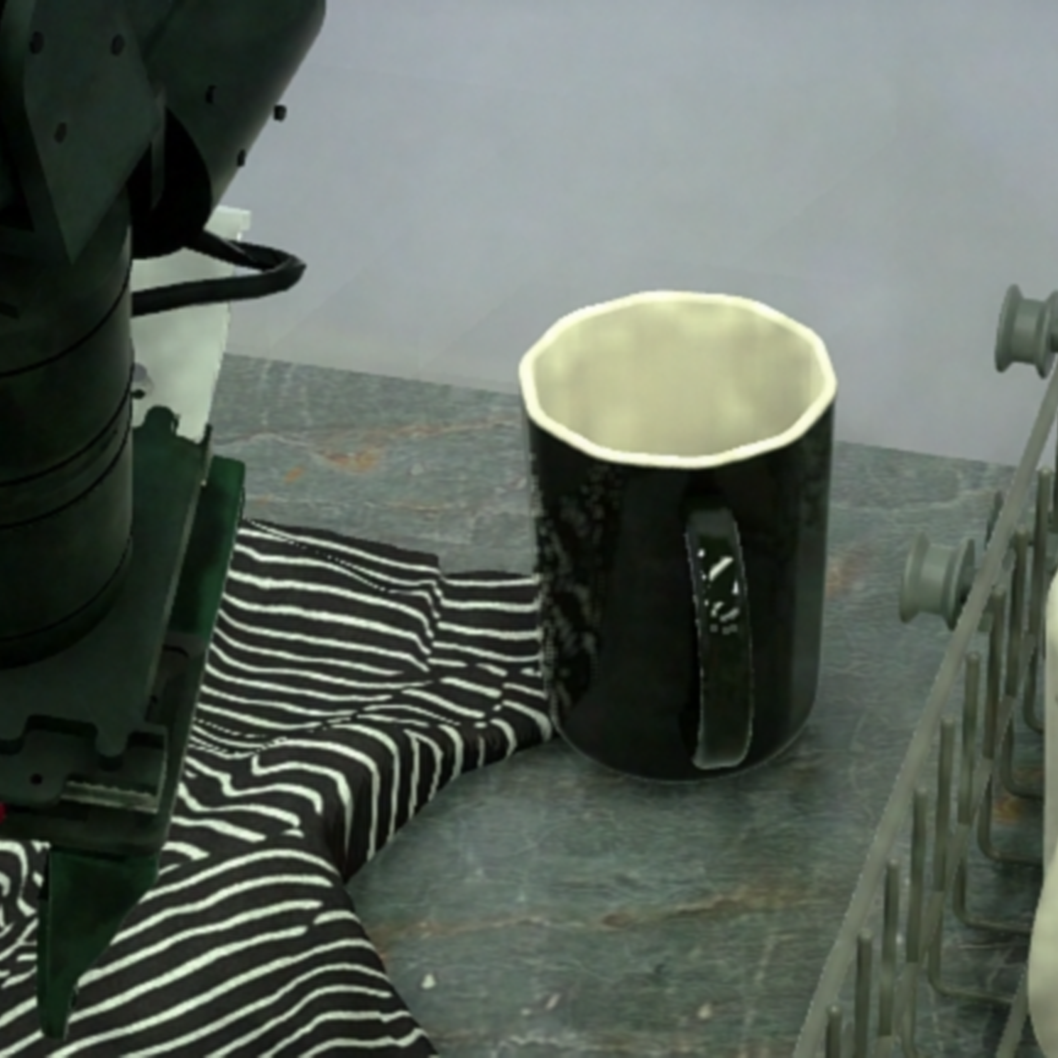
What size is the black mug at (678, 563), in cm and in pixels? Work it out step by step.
Physical size ≈ 13.6 cm
Edges: (678, 292), (678, 783)
Apparent size = 783 - 292 = 491 px
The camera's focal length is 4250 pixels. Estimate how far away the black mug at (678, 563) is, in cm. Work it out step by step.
Distance from the camera = focal length · physical size / apparent size = 4250 · 13.6 / 491 = 117.7 cm
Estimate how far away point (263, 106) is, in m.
0.80
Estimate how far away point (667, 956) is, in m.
1.13
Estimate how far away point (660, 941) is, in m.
1.14
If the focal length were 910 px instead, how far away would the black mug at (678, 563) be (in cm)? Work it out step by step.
Distance from the camera = focal length · physical size / apparent size = 910 · 13.6 / 491 = 25.2 cm
